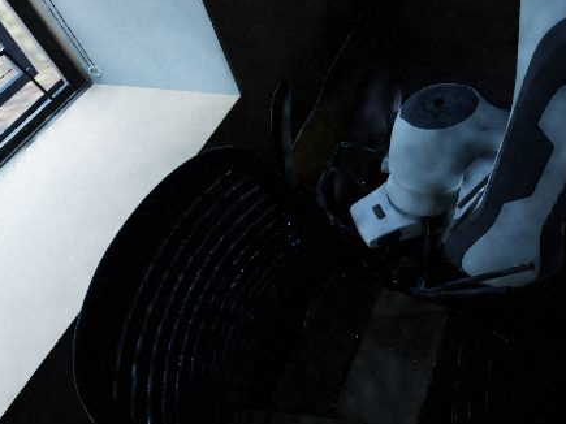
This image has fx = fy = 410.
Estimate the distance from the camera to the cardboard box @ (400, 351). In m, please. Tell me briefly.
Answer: The cardboard box @ (400, 351) is at a depth of 0.617 m.
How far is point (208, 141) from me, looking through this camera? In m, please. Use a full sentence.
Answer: Seen from the camera, point (208, 141) lies at a depth of 0.809 m.
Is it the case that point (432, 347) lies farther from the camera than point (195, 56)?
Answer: no
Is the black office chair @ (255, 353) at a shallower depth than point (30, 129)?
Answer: yes
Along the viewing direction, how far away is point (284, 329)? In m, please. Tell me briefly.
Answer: The camera's distance to point (284, 329) comes out to 0.857 m.
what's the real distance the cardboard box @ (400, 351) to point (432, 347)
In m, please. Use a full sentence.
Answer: Taking depth into account, the cardboard box @ (400, 351) and point (432, 347) are 0.050 m apart.
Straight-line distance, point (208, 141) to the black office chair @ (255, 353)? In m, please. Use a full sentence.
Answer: The direct distance between point (208, 141) and the black office chair @ (255, 353) works out to 0.427 m.
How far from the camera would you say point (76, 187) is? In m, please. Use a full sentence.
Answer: Relative to the camera, point (76, 187) sits at a depth of 0.821 m.
